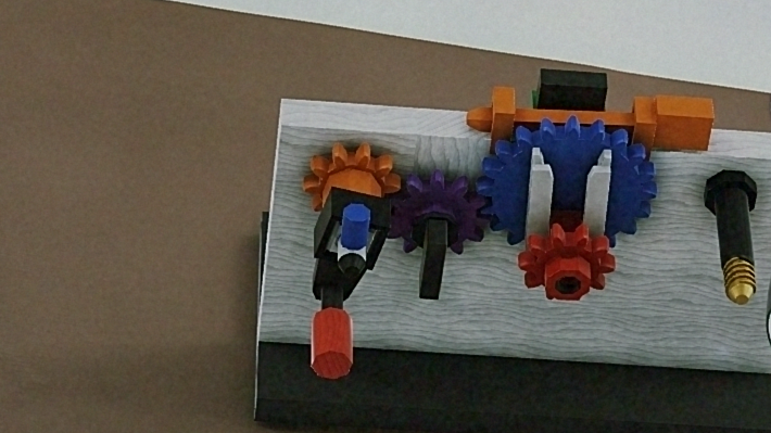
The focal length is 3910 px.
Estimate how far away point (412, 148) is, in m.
2.31
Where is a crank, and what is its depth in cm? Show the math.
Location: (330, 360)
Opposite edges: (312, 368), (362, 193)
Apparent size = √((362 − 312)² + (368 − 193)²) = 182 px
Actual size ≈ 10.8 cm
Distance = focal length × actual size ÷ apparent size = 3910 × 10.8 ÷ 182 = 232.0 cm
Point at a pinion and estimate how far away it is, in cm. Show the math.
Location: (354, 167)
Opposite edges: (303, 182), (391, 164)
Apparent size = √((391 − 303)² + (182 − 164)²) = 90 px
Actual size ≈ 5.5 cm
Distance = focal length × actual size ÷ apparent size = 3910 × 5.5 ÷ 90 = 238.9 cm
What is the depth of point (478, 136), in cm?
231.0
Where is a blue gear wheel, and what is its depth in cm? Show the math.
Location: (556, 173)
Opposite edges: (476, 184), (651, 180)
Apparent size = √((651 − 476)² + (184 − 180)²) = 175 px
Actual size ≈ 10.3 cm
Distance = focal length × actual size ÷ apparent size = 3910 × 10.3 ÷ 175 = 230.1 cm
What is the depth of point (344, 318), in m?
2.27
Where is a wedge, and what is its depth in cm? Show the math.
Location: (674, 117)
Opposite edges: (655, 121), (712, 125)
Apparent size = √((712 − 655)² + (125 − 121)²) = 57 px
Actual size ≈ 3.4 cm
Distance = focal length × actual size ÷ apparent size = 3910 × 3.4 ÷ 57 = 233.2 cm
